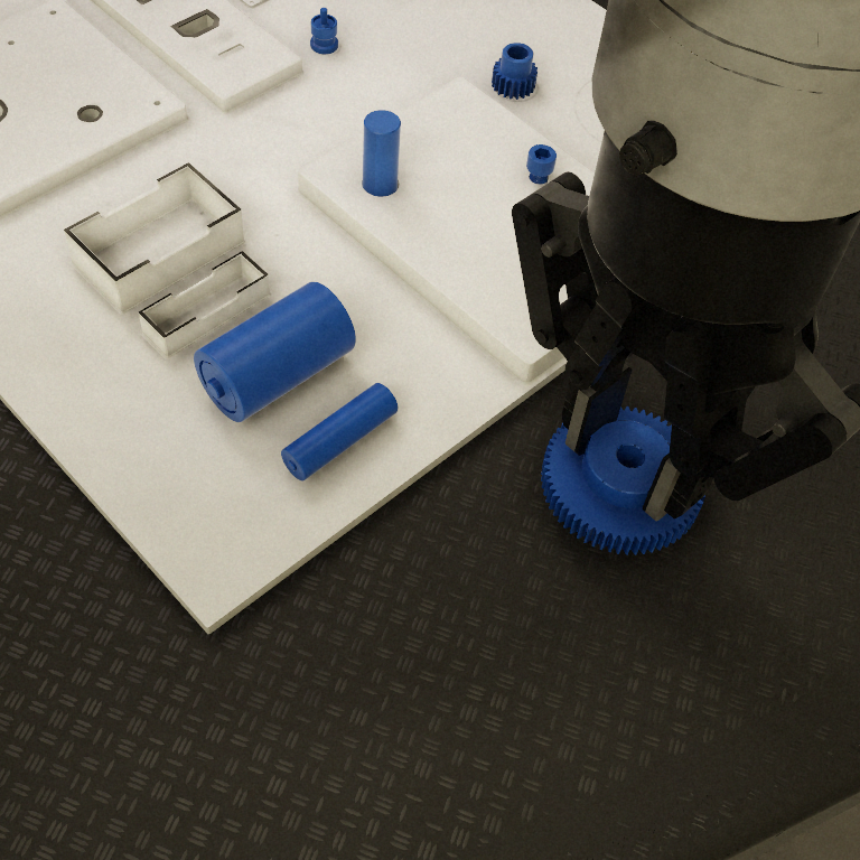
What length does the large blue cylinder @ (248, 351) have?
Answer:
about 0.064 m
Figure out whether the blue gear @ (517, 74) or the large blue cylinder @ (248, 351) is nearer the camera.
Answer:
the large blue cylinder
Looking at the picture, what's the actual width of the blue gear @ (517, 74)?
Answer:
about 0.022 m
What gripper opening do I need for the large blue cylinder @ (248, 351)?
Answer:
about 0.033 m
Along the viewing direction, how far away is the thin blue cylinder @ (336, 438)?
Answer:
about 0.474 m
camera to the blue peg distance pls
Answer:
about 0.542 m
